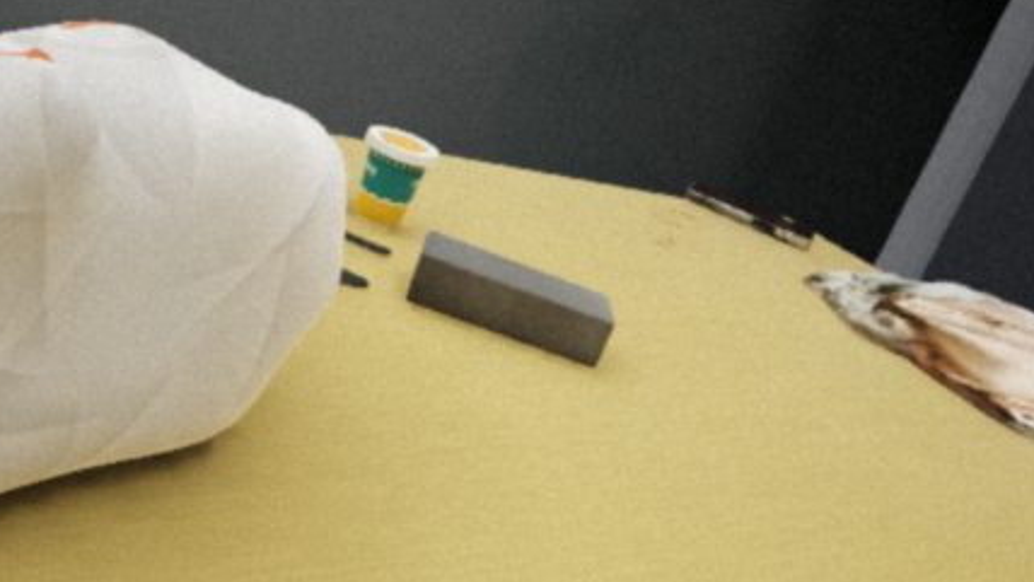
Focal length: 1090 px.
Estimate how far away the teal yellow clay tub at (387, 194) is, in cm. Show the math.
True size ~ 4.6 cm
Edge pixels: (374, 222), (396, 161)
Size in the image = sqrt((396 - 374)**2 + (222 - 161)**2) = 65 px
Depth = focal length * true size / size in the image = 1090 * 4.6 / 65 = 77.1 cm
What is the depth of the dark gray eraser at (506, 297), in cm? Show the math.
True size ~ 12.1 cm
Edge pixels: (415, 264), (608, 335)
Size in the image = sqrt((608 - 415)**2 + (335 - 264)**2) = 206 px
Depth = focal length * true size / size in the image = 1090 * 12.1 / 206 = 64.0 cm
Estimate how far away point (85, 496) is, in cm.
37.0
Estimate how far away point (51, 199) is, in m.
0.28
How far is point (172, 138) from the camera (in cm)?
31.9
